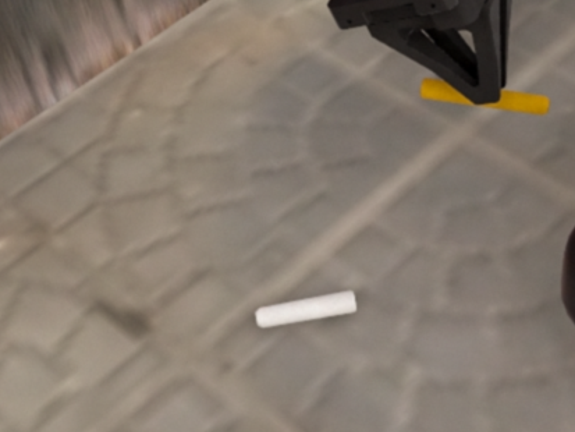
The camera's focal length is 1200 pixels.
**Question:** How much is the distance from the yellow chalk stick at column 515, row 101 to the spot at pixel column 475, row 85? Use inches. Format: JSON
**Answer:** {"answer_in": 1.0}

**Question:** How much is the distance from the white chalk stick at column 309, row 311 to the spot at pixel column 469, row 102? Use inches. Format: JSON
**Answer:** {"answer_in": 5.6}

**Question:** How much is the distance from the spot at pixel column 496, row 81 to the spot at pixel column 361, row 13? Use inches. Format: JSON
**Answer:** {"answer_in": 3.7}

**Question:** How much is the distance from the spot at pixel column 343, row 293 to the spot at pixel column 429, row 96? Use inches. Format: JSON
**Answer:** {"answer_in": 4.8}

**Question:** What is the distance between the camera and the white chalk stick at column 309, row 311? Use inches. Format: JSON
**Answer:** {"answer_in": 23.7}

